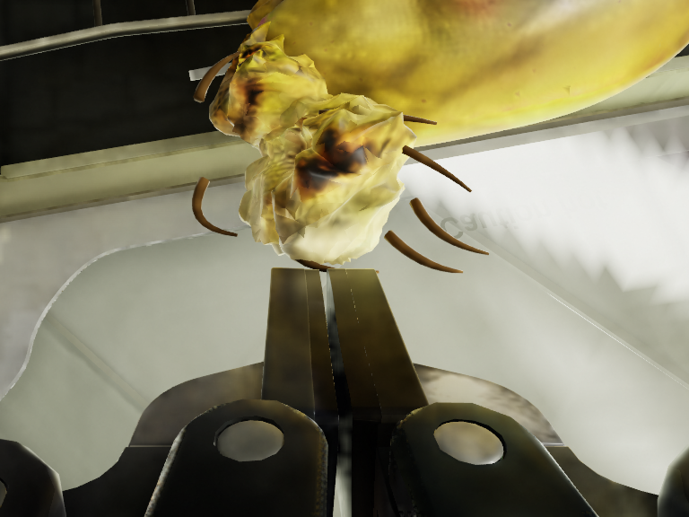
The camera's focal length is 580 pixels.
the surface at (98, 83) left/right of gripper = left
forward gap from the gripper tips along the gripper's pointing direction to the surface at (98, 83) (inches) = 3.4
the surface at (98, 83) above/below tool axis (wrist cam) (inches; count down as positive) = -1.2
